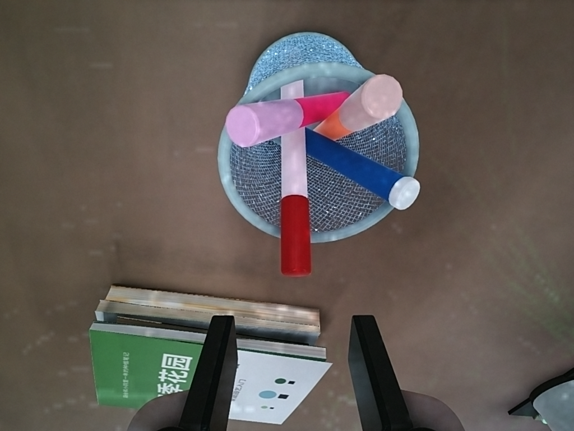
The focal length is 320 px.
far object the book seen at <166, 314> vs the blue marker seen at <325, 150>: book
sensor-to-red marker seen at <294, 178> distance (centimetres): 17
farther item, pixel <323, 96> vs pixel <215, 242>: pixel <215, 242>
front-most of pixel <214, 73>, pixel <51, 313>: pixel <214, 73>
